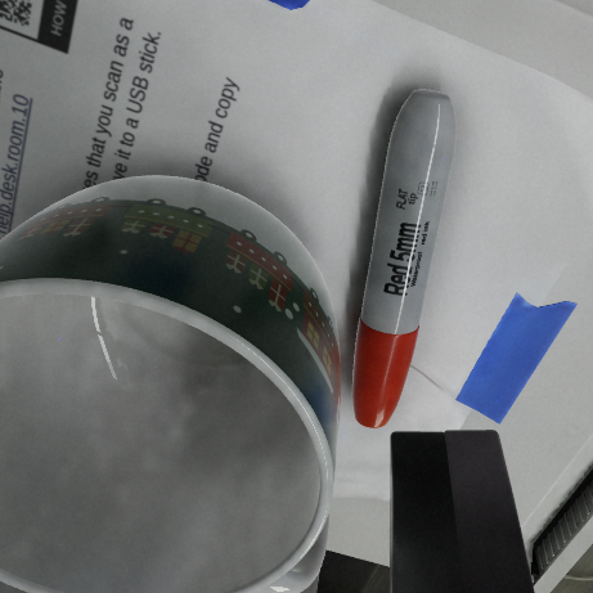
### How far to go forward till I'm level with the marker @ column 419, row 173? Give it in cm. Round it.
13

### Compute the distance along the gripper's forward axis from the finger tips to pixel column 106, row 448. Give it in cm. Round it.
12

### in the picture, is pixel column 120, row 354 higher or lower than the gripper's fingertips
Higher.

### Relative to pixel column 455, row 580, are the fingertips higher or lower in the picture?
Higher.

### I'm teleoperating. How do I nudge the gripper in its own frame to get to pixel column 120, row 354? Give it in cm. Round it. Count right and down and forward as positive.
-11, 7, 15

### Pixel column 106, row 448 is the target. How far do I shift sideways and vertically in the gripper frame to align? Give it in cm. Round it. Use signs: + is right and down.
-11, 9

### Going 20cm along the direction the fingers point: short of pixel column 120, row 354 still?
No.

